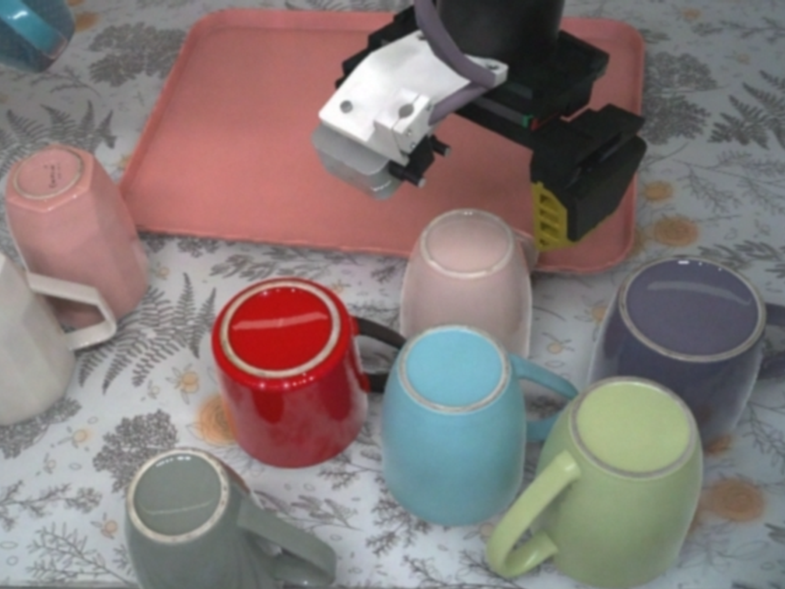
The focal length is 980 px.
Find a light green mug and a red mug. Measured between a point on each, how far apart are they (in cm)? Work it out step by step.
Light green mug: at (626, 536), depth ≈ 47.7 cm
Red mug: at (270, 389), depth ≈ 53.7 cm
Difference in the image plane ≈ 18.6 cm
Depth difference = 53.7 − 47.7 = 6.0 cm
Straight-line distance = √(difference in the image plane² + depth difference²) = √(18.6² + 6.0²) = 19.5 cm
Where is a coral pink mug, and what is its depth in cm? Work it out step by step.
Position in the image: (83, 203)
Edge pixels: (22, 260), (128, 212)
Apparent size = √((128 − 22)² + (260 − 212)²) = 116 px
Physical size ≈ 7.8 cm
Depth = focal length × physical size ÷ apparent size = 980 × 7.8 ÷ 116 = 65.9 cm
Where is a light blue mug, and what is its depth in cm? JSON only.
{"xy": [470, 462], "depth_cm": 50.7}
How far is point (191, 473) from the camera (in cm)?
49.3
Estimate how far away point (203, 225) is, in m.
0.73
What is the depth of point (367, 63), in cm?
44.5
